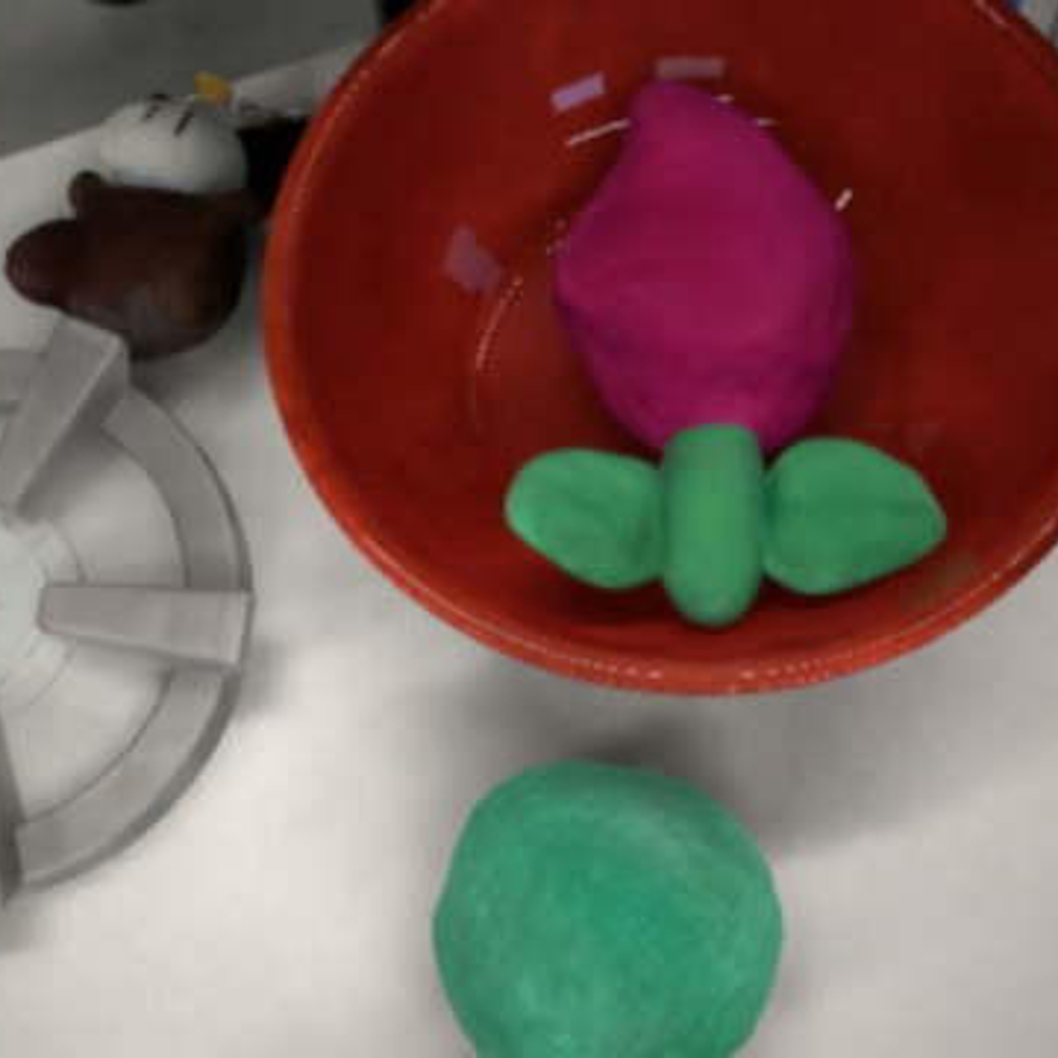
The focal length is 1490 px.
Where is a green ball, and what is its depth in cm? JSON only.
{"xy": [601, 933], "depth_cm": 25.5}
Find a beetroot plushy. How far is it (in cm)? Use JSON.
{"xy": [730, 242], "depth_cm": 28.0}
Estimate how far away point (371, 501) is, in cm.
27.6
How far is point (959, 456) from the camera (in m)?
0.290
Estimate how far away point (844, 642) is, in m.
0.247
